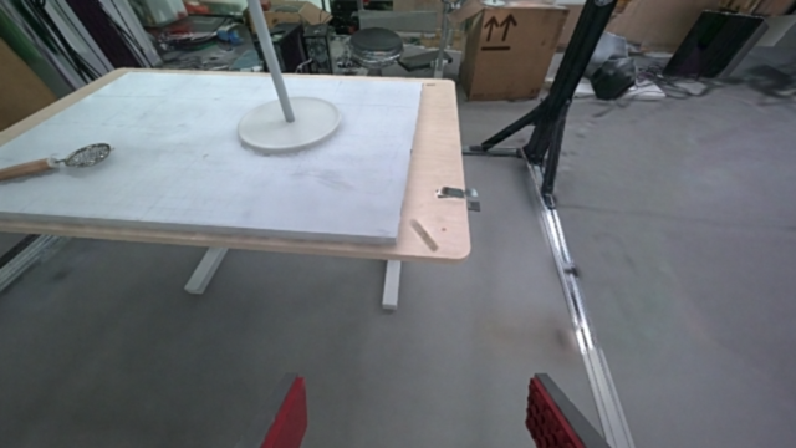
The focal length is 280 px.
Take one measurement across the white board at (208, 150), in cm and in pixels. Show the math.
Actual span ≈ 78.6 cm
Opposite edges: (16, 137), (408, 164)
Span in pixels = √((408 − 16)² + (164 − 137)²) = 393 px
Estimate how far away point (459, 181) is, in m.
0.51
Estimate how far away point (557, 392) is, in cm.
9.7
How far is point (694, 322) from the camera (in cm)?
95.1
